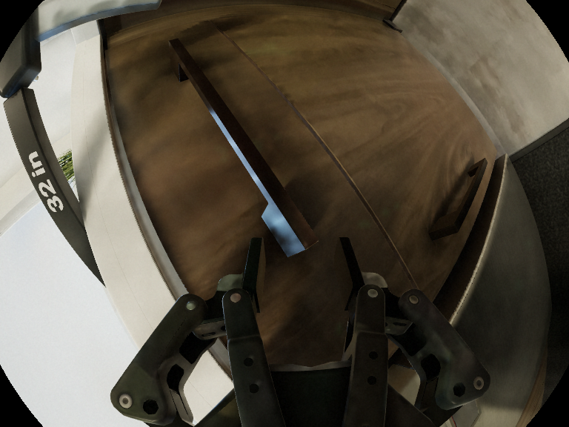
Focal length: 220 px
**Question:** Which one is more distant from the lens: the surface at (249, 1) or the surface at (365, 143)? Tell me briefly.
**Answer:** The surface at (249, 1), I'd say.

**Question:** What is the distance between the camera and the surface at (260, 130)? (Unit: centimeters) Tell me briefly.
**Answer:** 17.4 centimeters.

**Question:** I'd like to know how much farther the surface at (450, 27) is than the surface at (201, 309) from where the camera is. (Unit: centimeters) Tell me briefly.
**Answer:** Around 28.5 centimeters deeper.

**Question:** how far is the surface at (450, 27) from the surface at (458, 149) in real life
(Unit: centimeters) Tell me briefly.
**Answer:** About 50.4 centimeters apart.

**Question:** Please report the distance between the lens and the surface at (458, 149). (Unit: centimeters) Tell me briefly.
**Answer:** Maybe 28.2 centimeters.

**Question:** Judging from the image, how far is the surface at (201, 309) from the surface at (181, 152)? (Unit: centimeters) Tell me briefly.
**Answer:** 11.9 centimeters or so.

